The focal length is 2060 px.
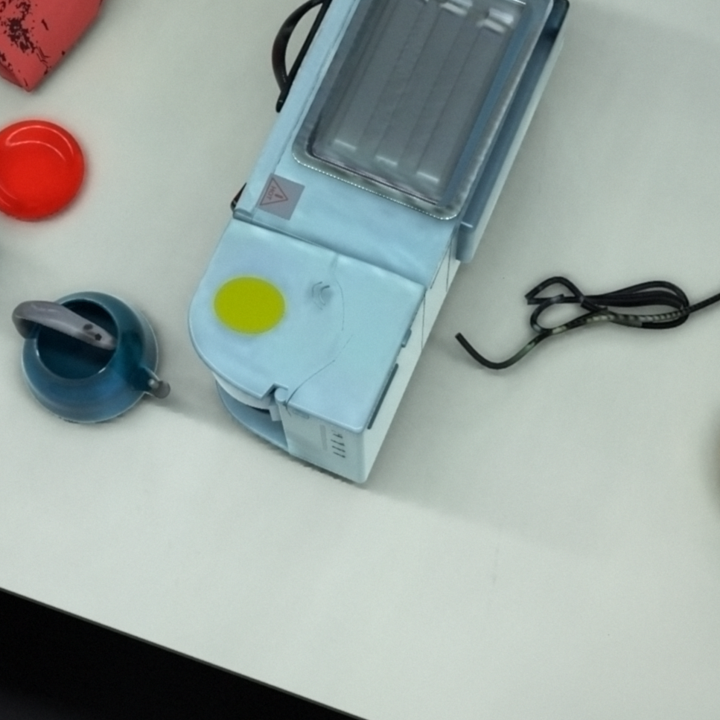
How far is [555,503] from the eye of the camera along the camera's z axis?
1867 millimetres

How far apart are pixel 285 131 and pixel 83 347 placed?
0.311 meters

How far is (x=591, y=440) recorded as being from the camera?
1.882 m

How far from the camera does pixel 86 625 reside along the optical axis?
2.637 m

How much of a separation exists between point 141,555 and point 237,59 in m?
0.490

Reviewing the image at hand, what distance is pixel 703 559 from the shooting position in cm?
185.2

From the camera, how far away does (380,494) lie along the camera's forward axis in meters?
1.872

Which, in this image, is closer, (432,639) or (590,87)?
(432,639)

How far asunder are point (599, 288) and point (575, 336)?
0.051 meters

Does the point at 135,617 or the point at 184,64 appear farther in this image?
the point at 184,64

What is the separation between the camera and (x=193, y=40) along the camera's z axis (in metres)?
1.994

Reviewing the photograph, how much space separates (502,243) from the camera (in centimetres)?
193.4

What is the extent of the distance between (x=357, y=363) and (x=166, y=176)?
372mm

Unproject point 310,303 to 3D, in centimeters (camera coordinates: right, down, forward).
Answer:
(-4.1, -4.7, 170.0)

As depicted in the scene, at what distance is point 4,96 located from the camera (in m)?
1.982

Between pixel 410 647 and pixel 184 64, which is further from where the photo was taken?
pixel 184 64

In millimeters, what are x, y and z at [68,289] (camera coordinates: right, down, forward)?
(-272, -66, 1929)
